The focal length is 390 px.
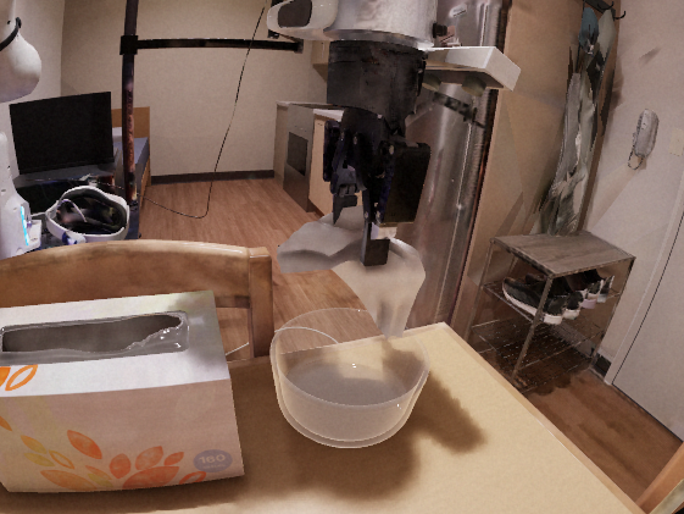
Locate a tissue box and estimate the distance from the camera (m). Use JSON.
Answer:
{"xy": [61, 368], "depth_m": 0.221}

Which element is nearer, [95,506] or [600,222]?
[95,506]

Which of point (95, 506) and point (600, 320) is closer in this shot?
point (95, 506)

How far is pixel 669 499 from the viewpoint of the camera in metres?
0.096

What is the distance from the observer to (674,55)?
1.086 metres

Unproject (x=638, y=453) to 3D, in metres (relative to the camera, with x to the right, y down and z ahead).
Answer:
(1.195, 0.793, 1.122)

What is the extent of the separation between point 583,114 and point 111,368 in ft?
5.607

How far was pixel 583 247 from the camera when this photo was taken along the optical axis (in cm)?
143.8

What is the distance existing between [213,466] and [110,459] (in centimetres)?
8.5

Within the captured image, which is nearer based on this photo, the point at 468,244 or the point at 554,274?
the point at 554,274

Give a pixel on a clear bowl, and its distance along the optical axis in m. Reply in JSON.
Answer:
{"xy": [340, 383], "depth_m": 0.407}

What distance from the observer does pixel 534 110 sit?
1.269 meters

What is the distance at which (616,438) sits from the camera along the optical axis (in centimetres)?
121.0

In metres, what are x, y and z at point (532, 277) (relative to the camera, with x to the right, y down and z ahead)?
(0.756, 0.083, 1.433)

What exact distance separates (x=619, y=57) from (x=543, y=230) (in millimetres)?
941

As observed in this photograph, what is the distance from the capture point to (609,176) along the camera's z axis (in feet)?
5.038

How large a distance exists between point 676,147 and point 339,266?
1.724m

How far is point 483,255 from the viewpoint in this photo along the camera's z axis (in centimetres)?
145.5

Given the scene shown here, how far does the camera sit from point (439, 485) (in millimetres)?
299
